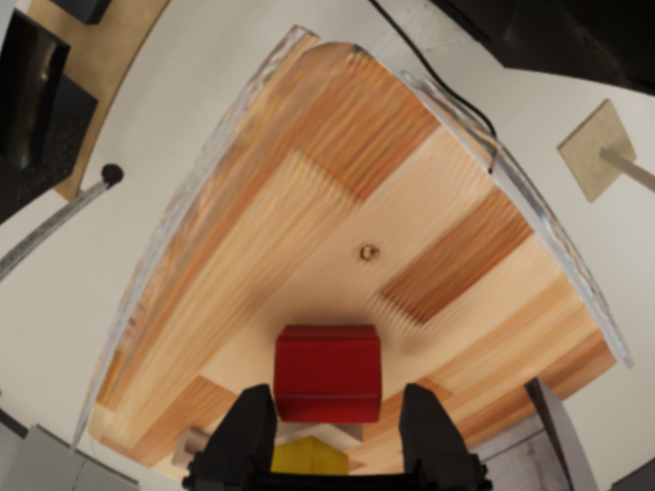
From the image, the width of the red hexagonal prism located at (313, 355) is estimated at 4 cm.
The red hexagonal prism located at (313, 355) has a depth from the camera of 13 cm.
